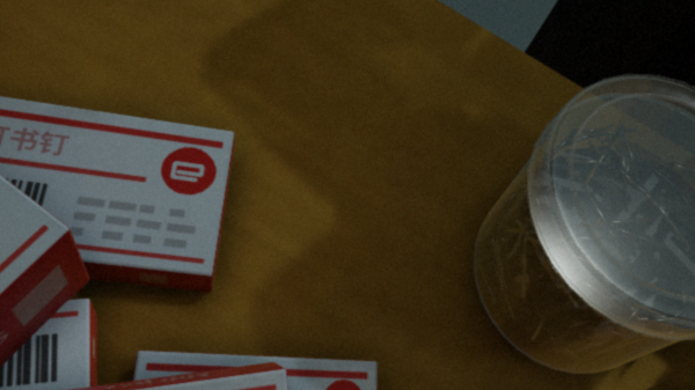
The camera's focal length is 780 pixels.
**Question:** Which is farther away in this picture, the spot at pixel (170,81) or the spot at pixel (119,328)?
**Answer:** The spot at pixel (170,81)

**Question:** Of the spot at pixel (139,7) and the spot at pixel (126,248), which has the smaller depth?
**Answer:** The spot at pixel (126,248)

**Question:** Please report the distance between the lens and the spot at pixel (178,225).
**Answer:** 0.176 m

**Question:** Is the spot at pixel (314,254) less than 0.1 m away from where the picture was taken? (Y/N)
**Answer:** N

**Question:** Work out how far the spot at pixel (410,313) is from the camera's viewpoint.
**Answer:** 0.189 m

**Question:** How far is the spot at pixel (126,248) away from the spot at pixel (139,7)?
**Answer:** 0.074 m

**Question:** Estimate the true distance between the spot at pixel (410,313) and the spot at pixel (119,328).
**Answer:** 0.067 m

